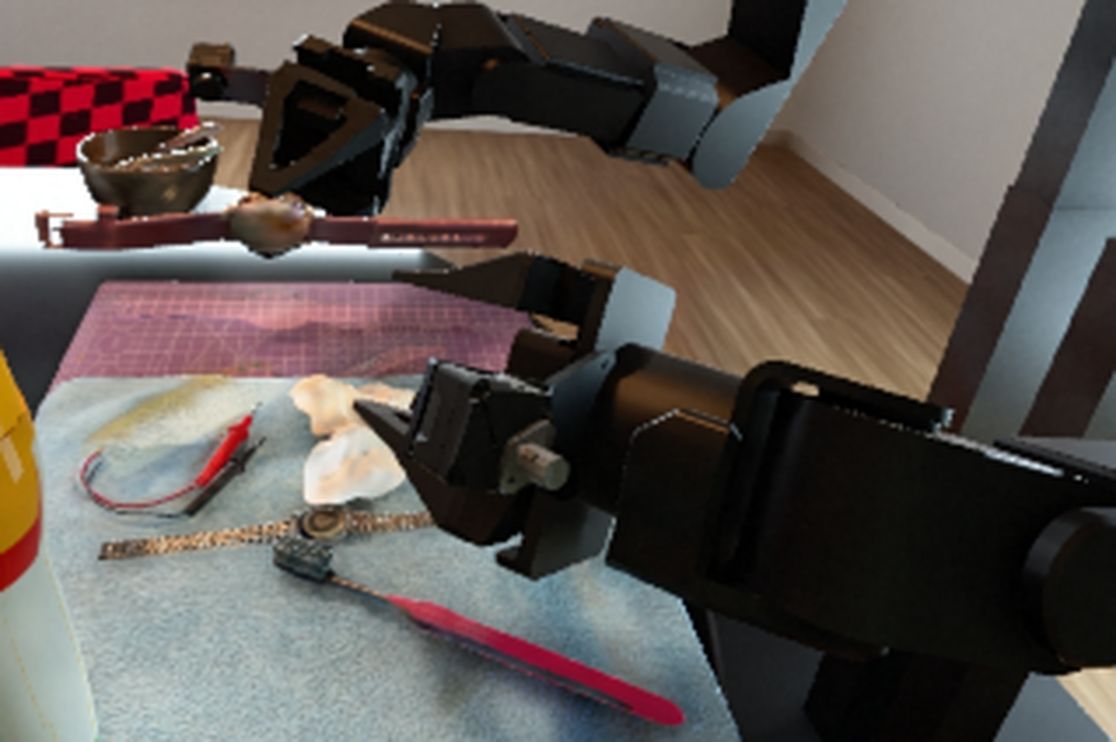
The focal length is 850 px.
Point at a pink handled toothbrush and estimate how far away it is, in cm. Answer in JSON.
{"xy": [299, 565], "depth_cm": 38.1}
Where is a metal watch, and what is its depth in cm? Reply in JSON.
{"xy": [299, 523], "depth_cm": 41.2}
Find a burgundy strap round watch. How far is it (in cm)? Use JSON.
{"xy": [253, 232], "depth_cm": 43.4}
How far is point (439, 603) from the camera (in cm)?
38.7
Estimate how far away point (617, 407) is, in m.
0.263
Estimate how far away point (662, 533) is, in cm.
24.9
